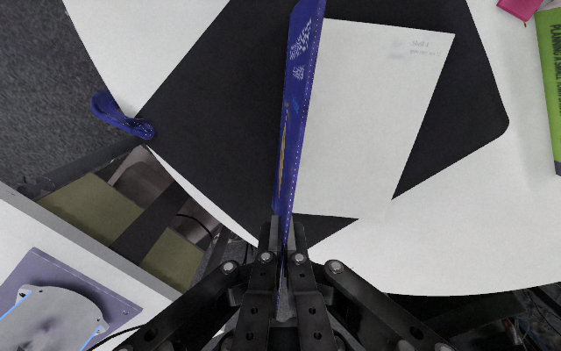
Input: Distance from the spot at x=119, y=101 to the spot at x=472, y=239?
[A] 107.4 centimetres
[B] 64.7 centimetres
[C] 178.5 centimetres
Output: [B] 64.7 centimetres
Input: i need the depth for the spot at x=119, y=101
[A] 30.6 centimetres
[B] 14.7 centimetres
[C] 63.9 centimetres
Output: [A] 30.6 centimetres
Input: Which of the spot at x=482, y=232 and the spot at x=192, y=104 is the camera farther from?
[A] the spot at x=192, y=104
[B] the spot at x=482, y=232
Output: [B] the spot at x=482, y=232
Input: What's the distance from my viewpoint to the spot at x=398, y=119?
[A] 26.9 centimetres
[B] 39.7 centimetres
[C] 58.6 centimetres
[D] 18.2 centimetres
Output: [A] 26.9 centimetres
